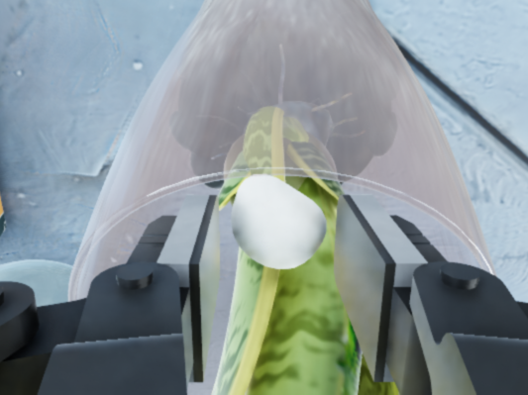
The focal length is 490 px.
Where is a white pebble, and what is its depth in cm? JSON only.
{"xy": [275, 218], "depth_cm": 10.5}
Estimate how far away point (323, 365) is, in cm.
12.2
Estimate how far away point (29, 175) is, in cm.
34.1
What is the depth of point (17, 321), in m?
0.06
